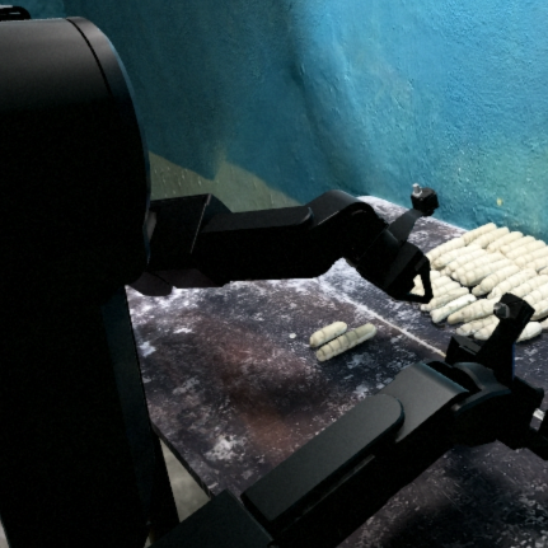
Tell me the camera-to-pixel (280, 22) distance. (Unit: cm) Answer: 151
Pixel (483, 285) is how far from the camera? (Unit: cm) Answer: 97
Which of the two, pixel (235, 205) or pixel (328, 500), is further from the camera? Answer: pixel (235, 205)
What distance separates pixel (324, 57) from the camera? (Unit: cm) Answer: 142
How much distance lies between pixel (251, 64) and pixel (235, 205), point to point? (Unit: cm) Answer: 48
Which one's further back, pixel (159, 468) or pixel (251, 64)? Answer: pixel (251, 64)
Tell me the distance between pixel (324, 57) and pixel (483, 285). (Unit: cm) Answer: 69
